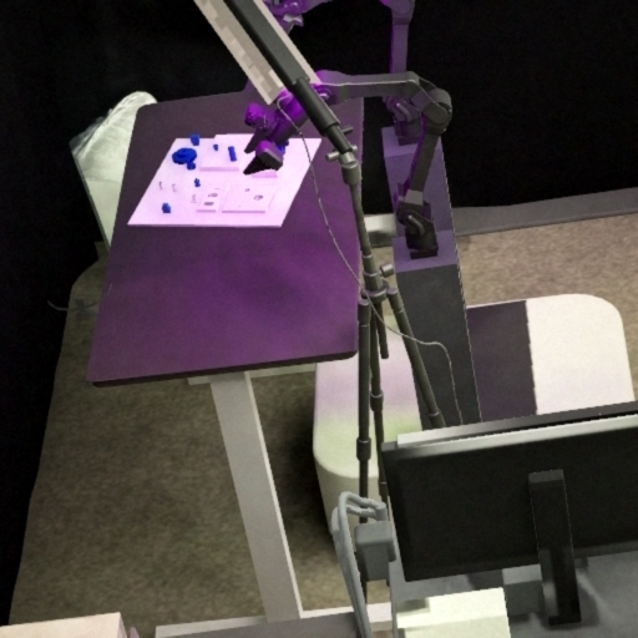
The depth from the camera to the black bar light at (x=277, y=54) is 449 cm.
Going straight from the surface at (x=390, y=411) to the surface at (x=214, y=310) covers 70 cm.
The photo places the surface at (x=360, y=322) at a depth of 456 cm.
